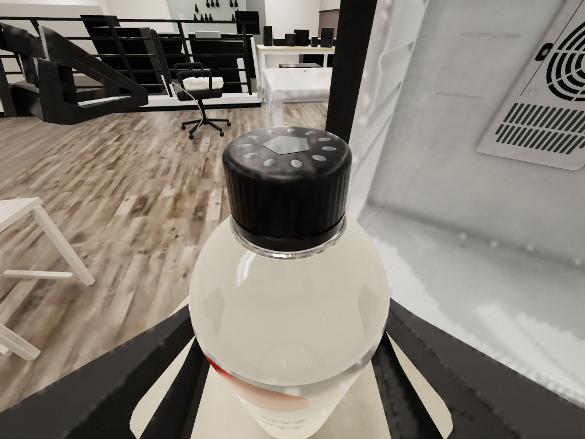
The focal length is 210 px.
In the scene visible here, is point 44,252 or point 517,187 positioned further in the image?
point 44,252

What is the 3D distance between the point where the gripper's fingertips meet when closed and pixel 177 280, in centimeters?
127.3

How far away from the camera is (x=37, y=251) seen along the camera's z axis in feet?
4.291

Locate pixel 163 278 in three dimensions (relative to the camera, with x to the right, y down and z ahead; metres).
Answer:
(-0.712, 0.327, 1.182)

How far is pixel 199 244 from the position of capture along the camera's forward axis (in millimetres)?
1365

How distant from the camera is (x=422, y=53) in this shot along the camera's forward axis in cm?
27.2

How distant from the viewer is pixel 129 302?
1082 mm

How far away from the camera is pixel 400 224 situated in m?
0.393

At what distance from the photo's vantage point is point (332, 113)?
0.160 m

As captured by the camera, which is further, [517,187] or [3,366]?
[3,366]

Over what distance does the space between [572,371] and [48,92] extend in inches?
22.08

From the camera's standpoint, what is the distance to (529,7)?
0.709 ft

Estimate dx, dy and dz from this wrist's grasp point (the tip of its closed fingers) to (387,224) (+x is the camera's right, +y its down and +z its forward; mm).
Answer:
(174, -29, 282)

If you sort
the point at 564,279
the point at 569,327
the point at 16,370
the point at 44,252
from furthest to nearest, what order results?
the point at 44,252 → the point at 16,370 → the point at 564,279 → the point at 569,327

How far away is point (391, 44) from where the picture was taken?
144mm

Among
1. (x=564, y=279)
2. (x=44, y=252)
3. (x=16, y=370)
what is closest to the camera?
(x=564, y=279)

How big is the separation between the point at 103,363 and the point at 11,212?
1343 millimetres

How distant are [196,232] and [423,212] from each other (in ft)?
4.523

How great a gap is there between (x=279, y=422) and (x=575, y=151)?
414mm

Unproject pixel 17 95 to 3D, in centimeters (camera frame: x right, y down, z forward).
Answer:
(-23.7, -10.7, 18.4)

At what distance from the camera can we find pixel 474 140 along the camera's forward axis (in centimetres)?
29.9

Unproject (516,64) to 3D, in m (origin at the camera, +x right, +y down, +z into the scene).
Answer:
(0.253, -0.175, 0.242)

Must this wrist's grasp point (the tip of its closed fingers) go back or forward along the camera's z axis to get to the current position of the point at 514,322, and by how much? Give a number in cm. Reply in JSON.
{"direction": "forward", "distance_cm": 15.6}

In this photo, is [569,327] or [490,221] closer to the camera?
[569,327]

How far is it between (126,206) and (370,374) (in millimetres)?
1955

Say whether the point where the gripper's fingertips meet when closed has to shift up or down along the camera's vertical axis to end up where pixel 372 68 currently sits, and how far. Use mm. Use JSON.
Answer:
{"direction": "up", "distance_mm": 132}

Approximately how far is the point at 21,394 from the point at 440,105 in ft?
5.143
